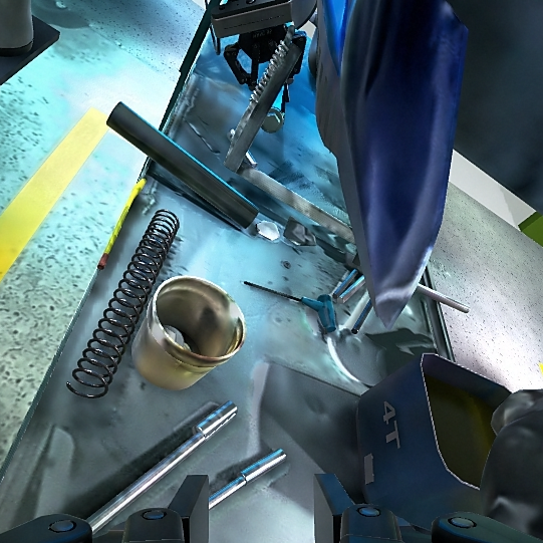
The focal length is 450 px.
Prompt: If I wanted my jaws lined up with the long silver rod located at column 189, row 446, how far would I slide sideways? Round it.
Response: Left: 0.07 meters

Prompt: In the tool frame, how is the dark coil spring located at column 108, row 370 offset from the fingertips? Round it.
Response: Left: 0.13 meters, up: 0.03 meters and forward: 0.24 meters

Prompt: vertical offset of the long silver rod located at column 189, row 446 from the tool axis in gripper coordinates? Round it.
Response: Down: 0.04 meters

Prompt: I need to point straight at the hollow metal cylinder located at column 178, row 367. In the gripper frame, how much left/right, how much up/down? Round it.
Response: Left: 0.08 meters and up: 0.03 meters

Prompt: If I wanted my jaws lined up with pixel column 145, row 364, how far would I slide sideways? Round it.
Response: Left: 0.11 meters

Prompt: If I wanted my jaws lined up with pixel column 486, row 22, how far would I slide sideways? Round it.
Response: Right: 0.17 meters

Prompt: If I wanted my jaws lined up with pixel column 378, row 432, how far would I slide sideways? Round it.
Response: Right: 0.13 meters

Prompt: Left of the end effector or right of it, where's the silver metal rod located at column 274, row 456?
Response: Right

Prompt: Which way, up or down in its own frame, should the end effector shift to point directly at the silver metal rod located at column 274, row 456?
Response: Down

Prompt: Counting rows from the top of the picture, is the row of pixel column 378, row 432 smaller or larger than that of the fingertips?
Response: Smaller

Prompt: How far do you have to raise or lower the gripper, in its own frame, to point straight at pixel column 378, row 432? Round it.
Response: Down: 0.04 meters

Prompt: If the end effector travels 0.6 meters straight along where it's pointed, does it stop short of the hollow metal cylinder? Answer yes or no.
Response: No

